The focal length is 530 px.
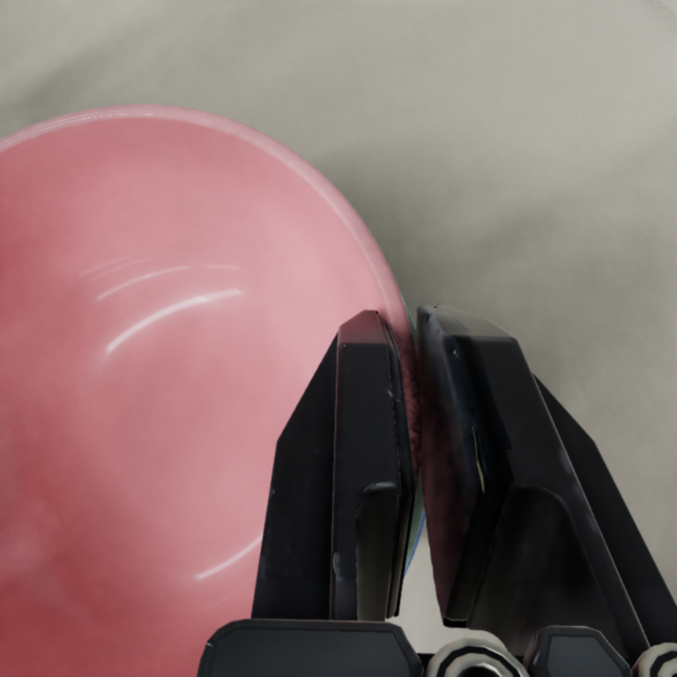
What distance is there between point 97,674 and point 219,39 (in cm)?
24.9

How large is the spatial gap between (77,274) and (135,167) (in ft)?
0.133

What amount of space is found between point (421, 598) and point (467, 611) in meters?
0.108

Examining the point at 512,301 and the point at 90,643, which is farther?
the point at 512,301

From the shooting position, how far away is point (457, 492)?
60 millimetres

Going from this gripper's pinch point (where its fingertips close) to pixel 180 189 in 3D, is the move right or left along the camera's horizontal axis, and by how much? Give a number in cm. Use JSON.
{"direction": "left", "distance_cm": 5.1}

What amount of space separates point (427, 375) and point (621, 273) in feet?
0.417

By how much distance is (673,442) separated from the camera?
16.1 centimetres

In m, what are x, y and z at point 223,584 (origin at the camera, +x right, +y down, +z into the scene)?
(-0.029, 0.061, 0.133)

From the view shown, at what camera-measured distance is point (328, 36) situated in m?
0.234

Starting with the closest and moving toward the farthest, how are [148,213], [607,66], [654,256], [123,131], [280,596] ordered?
1. [280,596]
2. [123,131]
3. [148,213]
4. [654,256]
5. [607,66]

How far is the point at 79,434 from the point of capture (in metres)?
0.154

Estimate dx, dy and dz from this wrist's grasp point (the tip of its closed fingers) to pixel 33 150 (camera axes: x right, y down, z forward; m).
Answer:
(-0.080, -0.041, 0.015)

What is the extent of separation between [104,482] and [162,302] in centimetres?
5.3

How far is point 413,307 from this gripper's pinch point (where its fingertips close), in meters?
0.087

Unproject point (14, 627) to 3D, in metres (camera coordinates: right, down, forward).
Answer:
(-0.076, 0.068, 0.125)

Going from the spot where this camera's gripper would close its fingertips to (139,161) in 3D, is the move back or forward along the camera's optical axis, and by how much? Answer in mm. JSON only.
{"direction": "forward", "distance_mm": 21}

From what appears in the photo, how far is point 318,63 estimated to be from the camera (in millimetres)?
231

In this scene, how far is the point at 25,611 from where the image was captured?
5.06 inches

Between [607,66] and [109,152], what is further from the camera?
[607,66]

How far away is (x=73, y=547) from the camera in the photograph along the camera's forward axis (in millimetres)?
142

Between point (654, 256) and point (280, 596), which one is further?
point (654, 256)

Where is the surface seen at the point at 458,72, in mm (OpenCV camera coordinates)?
(49, -107, 214)

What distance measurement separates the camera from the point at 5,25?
281 mm

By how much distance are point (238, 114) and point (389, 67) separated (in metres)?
0.067

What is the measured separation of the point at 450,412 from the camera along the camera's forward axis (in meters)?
0.065

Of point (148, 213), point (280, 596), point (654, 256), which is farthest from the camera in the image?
point (654, 256)
